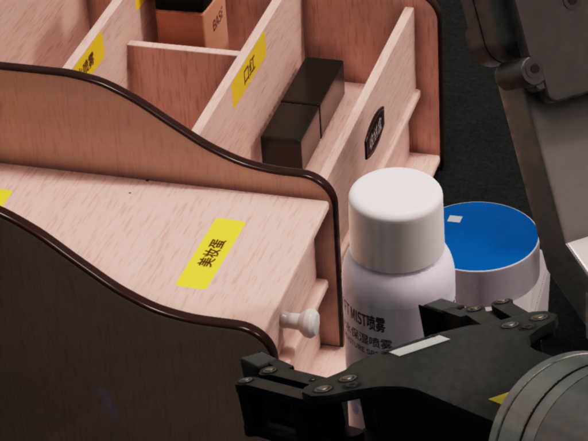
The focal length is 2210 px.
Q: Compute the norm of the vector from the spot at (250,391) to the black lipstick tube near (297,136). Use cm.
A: The actual distance between the spot at (250,391) and the black lipstick tube near (297,136) is close to 31.0 centimeters.
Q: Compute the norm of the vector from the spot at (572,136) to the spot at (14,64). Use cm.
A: The actual distance between the spot at (572,136) and the spot at (14,64) is close to 41.1 centimeters.
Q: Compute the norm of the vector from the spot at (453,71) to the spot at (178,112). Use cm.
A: The actual distance between the spot at (453,71) and the spot at (178,112) is close to 21.2 centimeters.
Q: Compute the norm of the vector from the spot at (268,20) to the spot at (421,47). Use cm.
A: The actual distance between the spot at (268,20) and the spot at (421,47) is close to 8.7 centimeters.
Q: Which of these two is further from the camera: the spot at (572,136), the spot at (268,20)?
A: Looking at the spot at (572,136) and the spot at (268,20), the one further back is the spot at (268,20).
